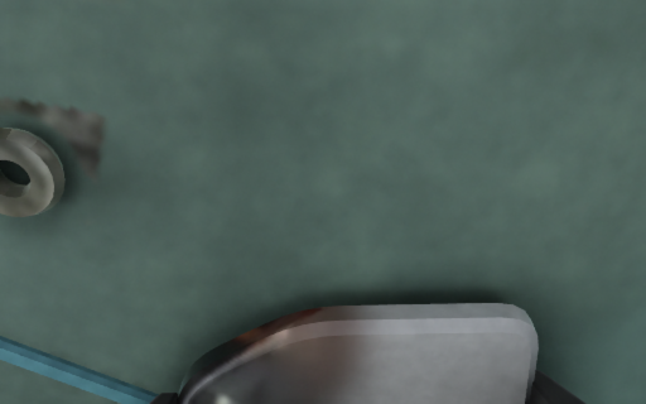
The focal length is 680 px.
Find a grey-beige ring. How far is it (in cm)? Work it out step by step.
Location: (34, 157)
Edges: (32, 133), (32, 215)
Apparent size = 215 - 133 = 82 px
True size ≈ 1.2 cm
Depth = focal length * true size / apparent size = 680 * 1.2 / 82 = 10.0 cm
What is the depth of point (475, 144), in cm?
9.6
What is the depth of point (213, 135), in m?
0.095
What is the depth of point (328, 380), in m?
0.101
